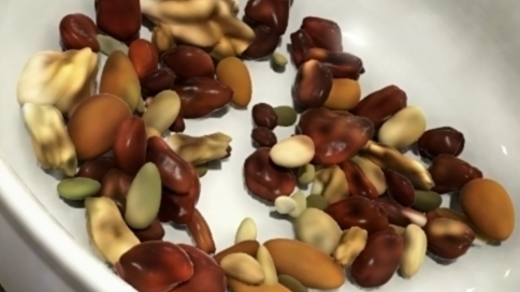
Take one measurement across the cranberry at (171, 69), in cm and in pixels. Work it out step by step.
True size ≈ 3.7 cm
Edges: (129, 50), (247, 105)
Size in pixels = sqrt((247 - 129)^2 + (105 - 50)^2) = 130 px
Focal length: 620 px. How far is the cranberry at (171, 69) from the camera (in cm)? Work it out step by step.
Distance = focal length * true size / size in pixels = 620 * 3.7 / 130 = 17.6 cm
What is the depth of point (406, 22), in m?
0.196
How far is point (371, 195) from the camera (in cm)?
16.3
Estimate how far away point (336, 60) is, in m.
0.185
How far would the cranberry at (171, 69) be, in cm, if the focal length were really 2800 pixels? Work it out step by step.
Distance = focal length * true size / size in pixels = 2800 * 3.7 / 130 = 79.7 cm
